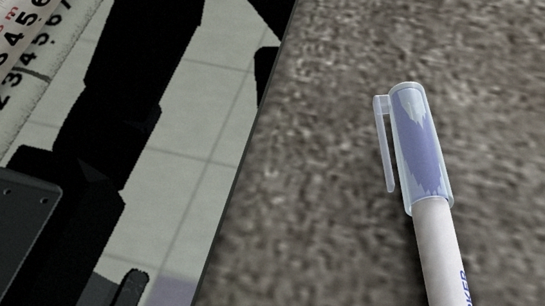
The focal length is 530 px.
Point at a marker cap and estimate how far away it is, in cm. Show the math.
Location: (414, 106)
Edges: (381, 156), (439, 142)
Size in the image = √((439 − 381)² + (156 − 142)²) = 60 px
Physical size ≈ 1.7 cm
Depth = focal length × physical size / size in the image = 530 × 1.7 / 60 = 15.0 cm
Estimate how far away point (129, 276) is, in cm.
14.0
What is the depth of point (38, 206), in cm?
15.0
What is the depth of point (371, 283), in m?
0.14
